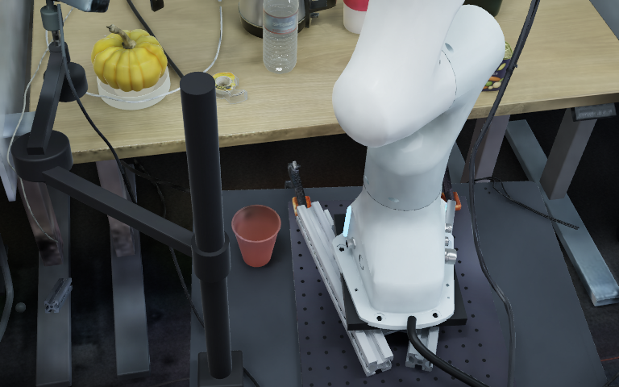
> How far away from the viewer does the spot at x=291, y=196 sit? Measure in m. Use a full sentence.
Seen from the camera, the spot at x=291, y=196 lies at a depth of 1.38 m.
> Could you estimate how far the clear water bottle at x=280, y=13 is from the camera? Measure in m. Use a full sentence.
The clear water bottle at x=280, y=13 lies at roughly 1.42 m from the camera.
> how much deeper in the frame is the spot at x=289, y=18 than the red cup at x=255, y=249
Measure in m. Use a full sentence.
The difference in camera distance, the spot at x=289, y=18 minus the red cup at x=255, y=249, is 0.21 m.
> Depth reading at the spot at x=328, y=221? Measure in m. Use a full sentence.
The distance from the camera to the spot at x=328, y=221 is 1.28 m.
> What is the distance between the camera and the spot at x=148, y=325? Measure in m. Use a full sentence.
The depth of the spot at x=148, y=325 is 2.10 m.
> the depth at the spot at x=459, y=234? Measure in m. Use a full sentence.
The scene depth at the spot at x=459, y=234 is 1.33 m.
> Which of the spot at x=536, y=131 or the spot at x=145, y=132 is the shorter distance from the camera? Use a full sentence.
For the spot at x=536, y=131 versus the spot at x=145, y=132, closer to the camera is the spot at x=145, y=132.
